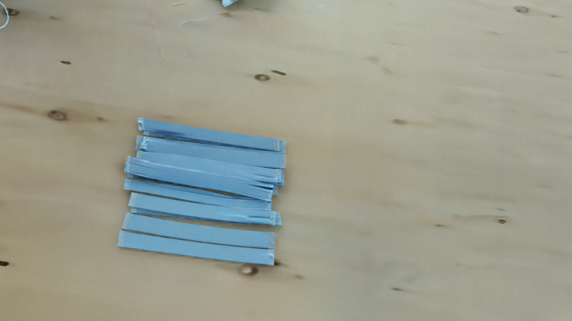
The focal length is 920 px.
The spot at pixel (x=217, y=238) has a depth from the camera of 52 centimeters.
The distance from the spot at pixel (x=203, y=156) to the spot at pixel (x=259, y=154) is 3 centimeters.
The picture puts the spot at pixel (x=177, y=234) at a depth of 52 centimeters.
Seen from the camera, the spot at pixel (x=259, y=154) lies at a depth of 56 centimeters.
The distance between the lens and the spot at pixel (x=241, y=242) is 52 centimeters.
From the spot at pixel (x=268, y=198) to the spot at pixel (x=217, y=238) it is 4 centimeters.
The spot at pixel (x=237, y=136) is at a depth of 57 centimeters.
